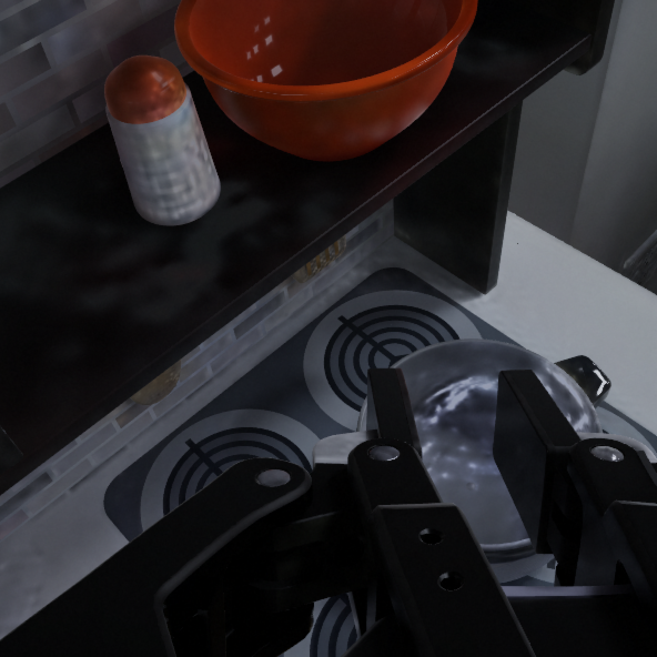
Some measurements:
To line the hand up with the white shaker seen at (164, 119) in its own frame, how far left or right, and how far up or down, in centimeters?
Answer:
The in-plane displacement from the gripper axis to the white shaker seen at (164, 119) amounts to 7.7 centimeters to the left and 5.2 centimeters up.
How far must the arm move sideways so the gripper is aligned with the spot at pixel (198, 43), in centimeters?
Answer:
Laterally, the spot at pixel (198, 43) lies away from the gripper tips by 6.9 centimeters to the left.
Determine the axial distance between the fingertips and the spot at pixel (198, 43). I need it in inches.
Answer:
Along the tool axis, the spot at pixel (198, 43) sits beyond the tool tip by 6.6 inches.
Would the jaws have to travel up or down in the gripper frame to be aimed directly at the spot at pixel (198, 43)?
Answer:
In the gripper frame, pointing straight at the spot at pixel (198, 43) requires the gripper to move up.
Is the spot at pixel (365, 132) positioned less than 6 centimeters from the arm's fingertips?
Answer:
No
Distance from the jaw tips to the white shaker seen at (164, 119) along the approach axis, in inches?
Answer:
The along-axis distance from the fingertips to the white shaker seen at (164, 119) works out to 4.9 inches.
